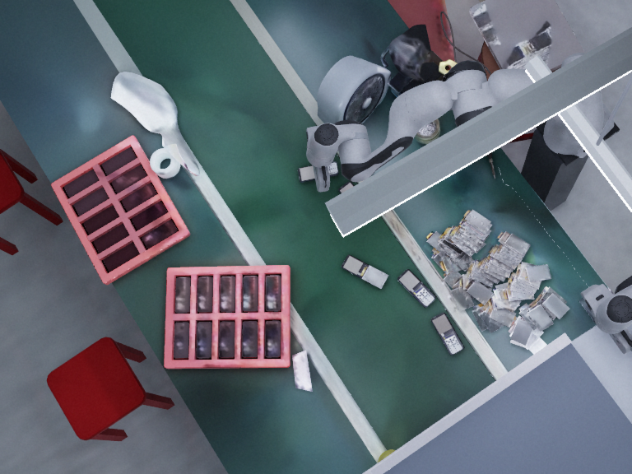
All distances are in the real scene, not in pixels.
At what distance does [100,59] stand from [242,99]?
52.1 cm

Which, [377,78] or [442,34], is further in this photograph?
[442,34]

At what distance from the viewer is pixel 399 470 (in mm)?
2548

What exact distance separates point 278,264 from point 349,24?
0.849 m

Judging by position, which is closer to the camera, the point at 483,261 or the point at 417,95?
the point at 417,95

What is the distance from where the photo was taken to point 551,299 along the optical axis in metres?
3.050

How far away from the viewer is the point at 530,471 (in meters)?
2.514

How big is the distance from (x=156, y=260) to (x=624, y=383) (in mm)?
1488

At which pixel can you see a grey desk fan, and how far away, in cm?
(359, 88), 303.9 cm

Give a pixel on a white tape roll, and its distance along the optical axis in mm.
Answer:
(158, 160), 3268 mm

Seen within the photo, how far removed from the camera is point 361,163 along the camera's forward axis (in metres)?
2.912

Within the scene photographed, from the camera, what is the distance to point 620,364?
2.760 m

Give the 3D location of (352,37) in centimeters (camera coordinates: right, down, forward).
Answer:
(12.3, -66.8, 332.2)

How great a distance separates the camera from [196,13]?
11.194 ft

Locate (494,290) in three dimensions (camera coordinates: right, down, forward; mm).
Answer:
(553, 167, 3069)

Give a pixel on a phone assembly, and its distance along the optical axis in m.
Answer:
(417, 286), 3.109 m

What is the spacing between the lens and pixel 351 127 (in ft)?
9.658

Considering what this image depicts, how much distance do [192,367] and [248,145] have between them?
75.1 cm

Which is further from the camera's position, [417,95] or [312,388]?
[312,388]

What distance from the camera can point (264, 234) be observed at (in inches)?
126.42

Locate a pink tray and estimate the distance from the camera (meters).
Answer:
(92, 254), 3.227 meters
